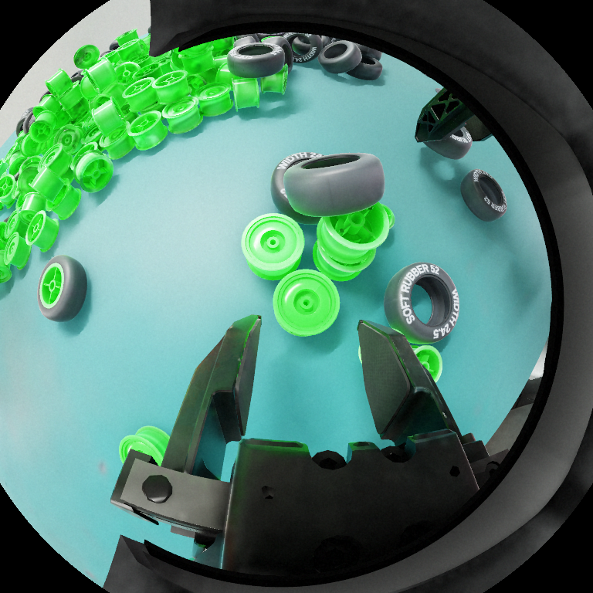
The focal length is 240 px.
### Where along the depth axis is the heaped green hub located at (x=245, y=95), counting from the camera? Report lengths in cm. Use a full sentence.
The camera is separated from the heaped green hub located at (x=245, y=95) by 14.9 centimeters.

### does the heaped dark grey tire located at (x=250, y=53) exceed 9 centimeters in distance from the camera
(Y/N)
Y

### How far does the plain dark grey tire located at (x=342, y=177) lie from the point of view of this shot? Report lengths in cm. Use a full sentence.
Relative to the camera, the plain dark grey tire located at (x=342, y=177) sits at a depth of 8.7 centimeters.

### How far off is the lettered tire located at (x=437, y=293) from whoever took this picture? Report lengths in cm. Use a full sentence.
The estimated depth of the lettered tire located at (x=437, y=293) from the camera is 14.5 centimeters.

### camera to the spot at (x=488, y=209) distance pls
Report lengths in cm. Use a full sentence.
In this image, the depth of the spot at (x=488, y=209) is roughly 14.8 centimeters.

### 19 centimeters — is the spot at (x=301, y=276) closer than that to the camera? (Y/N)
Y

